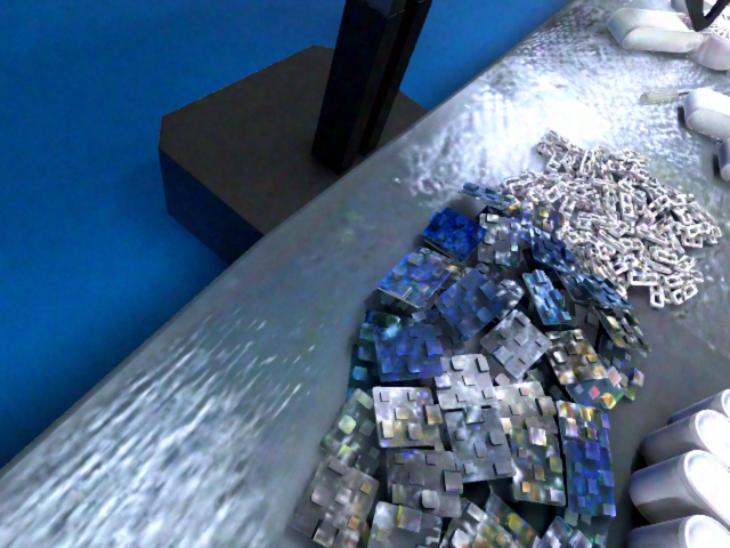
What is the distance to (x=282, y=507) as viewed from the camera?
181 mm

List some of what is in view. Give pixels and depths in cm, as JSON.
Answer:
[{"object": "loose circuit board", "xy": [420, 420], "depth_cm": 20.3}]

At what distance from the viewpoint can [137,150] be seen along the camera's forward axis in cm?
118.0

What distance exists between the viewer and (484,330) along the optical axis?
252 mm

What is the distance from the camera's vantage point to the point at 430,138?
0.33 metres

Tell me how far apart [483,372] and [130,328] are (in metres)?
0.90

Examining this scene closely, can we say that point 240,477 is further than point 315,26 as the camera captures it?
No

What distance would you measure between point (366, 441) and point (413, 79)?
1.69 m

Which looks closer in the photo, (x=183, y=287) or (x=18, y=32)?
(x=183, y=287)

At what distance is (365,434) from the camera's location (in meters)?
0.20

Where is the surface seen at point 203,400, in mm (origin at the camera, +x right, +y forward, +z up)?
(-69, 194, -54)

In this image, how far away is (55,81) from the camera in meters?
1.23

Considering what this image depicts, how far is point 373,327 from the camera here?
0.22 m

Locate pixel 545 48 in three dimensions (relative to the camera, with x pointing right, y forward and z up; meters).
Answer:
(0.178, 0.447, 0.222)

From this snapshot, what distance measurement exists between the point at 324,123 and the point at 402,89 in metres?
0.83

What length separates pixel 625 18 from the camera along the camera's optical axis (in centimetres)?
48.5

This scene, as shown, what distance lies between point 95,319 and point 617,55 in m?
0.99

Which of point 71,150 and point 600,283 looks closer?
point 600,283
